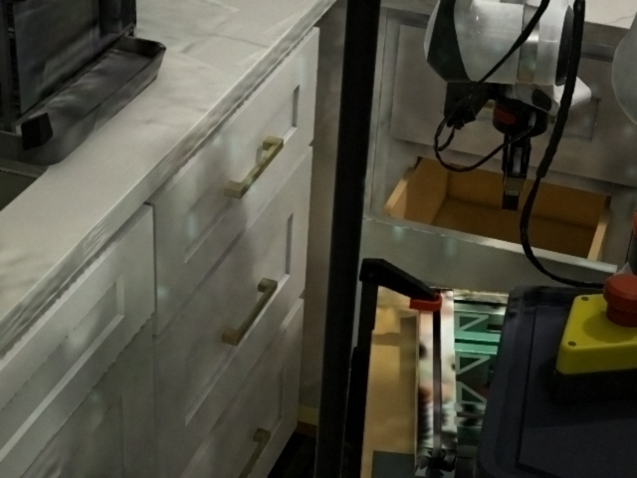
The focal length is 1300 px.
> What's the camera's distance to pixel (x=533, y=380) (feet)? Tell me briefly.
Somewhere near 3.5 ft.
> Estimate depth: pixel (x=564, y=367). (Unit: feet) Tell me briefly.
Roughly 3.3 ft from the viewpoint.
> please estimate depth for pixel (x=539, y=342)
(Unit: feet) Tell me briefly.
3.6 ft, roughly.
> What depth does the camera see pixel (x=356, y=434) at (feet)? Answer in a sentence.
The depth is 5.0 ft.
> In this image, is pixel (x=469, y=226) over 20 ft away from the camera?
no
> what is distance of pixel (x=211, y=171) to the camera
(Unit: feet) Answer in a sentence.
That's 5.1 ft.
